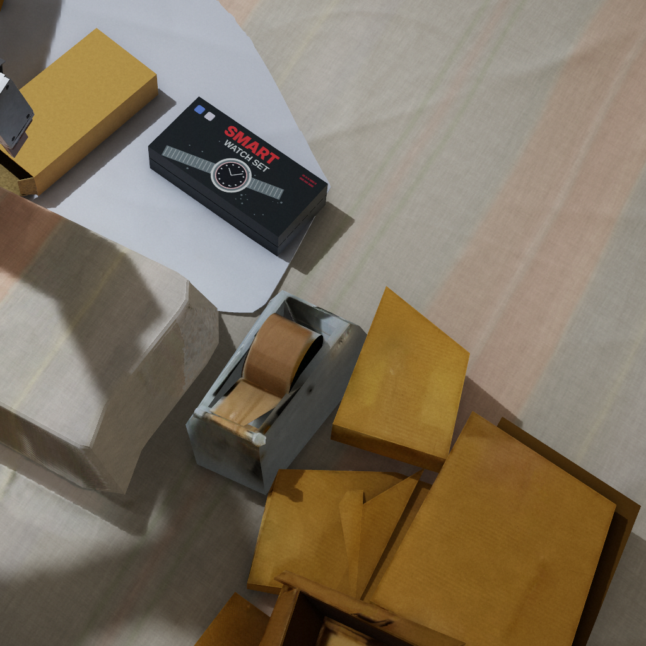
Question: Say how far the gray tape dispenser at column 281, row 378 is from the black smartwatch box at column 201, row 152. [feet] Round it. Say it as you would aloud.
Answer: One foot

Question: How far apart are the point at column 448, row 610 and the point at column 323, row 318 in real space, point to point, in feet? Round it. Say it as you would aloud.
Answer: One foot

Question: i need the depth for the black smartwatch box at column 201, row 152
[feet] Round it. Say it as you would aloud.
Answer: Five feet

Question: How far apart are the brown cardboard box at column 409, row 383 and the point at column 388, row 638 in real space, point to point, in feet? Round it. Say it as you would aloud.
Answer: One foot

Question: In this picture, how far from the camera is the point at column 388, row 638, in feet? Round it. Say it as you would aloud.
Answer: Four feet

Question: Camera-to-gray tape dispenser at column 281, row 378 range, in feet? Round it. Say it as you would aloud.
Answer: Five feet

